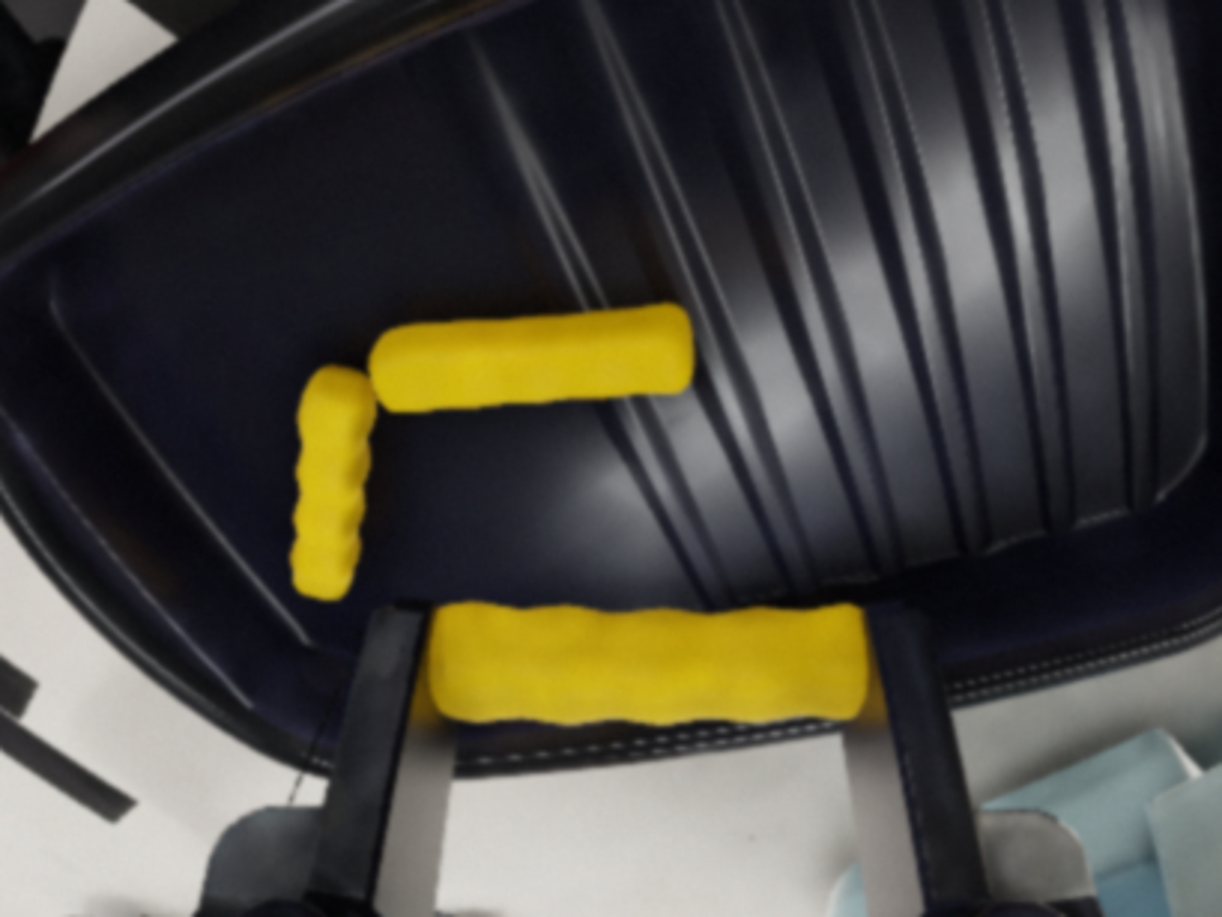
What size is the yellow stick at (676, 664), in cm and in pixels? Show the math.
Real span ≈ 4.8 cm
Edges: (430, 664), (865, 664)
Span in the image = 865 - 430 = 435 px
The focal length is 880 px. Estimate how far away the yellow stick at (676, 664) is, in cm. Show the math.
Distance = focal length * real span / span in the image = 880 * 4.8 / 435 = 9.7 cm
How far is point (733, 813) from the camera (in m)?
0.23
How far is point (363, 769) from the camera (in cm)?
7.8
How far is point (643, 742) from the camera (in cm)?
16.3
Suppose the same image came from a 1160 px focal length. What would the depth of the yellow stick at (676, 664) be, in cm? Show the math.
Distance = focal length * real span / span in the image = 1160 * 4.8 / 435 = 12.8 cm
